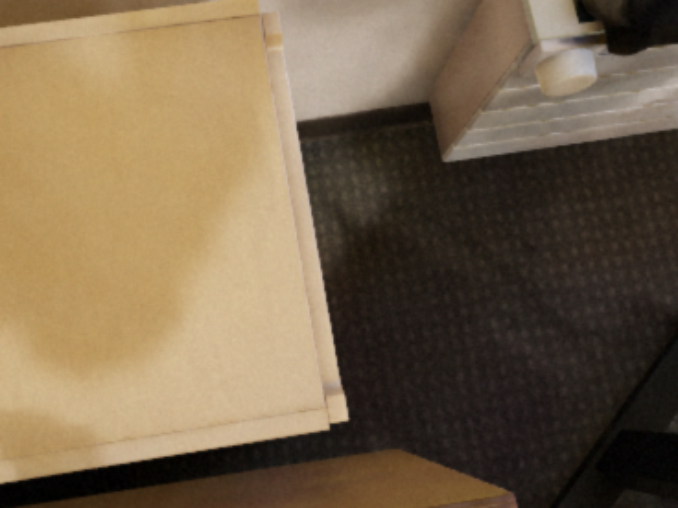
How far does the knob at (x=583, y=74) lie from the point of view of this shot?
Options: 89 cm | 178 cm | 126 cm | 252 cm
89 cm

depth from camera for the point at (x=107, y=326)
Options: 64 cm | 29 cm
64 cm

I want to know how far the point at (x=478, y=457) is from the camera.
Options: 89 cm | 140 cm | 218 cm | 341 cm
140 cm

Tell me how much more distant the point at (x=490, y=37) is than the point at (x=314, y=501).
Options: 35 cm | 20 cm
20 cm

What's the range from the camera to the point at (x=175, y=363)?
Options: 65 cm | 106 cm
65 cm

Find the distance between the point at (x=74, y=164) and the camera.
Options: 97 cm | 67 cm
67 cm

